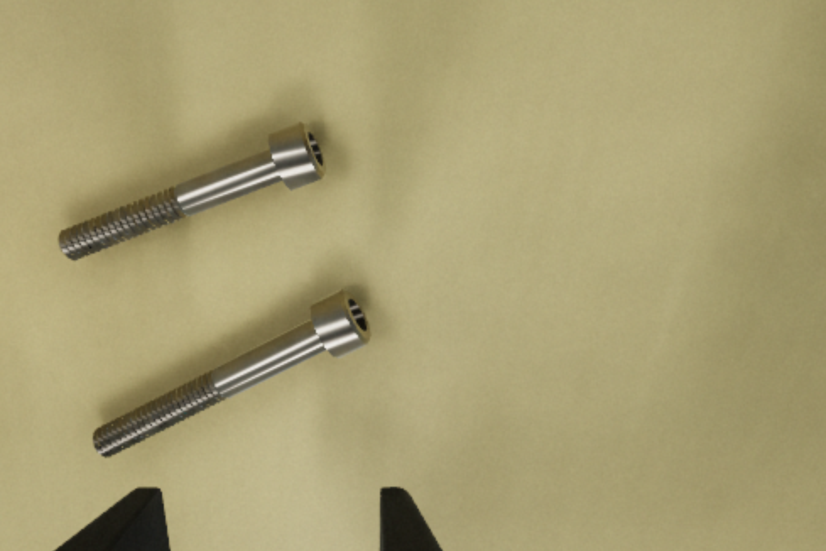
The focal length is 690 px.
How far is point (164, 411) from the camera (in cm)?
11.0
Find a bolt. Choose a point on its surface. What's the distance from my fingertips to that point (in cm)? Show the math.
Where the fingertips would meet: at (273, 527), depth ≈ 8.6 cm
Bolt: at (237, 180), depth ≈ 9.5 cm
Forward = object depth - fingertip depth = 9.5 - 8.6 = 0.9 cm
Right of the fingertips ≈ -0.6 cm
Down from the fingertips ≈ -4.4 cm
Total distance = sqrt(forward^2 + right^2 + down^2) = sqrt(0.9^2 + (-0.6)^2 + (-4.4)^2) = 4.5 cm
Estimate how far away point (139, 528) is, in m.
0.075
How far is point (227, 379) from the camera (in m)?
0.107
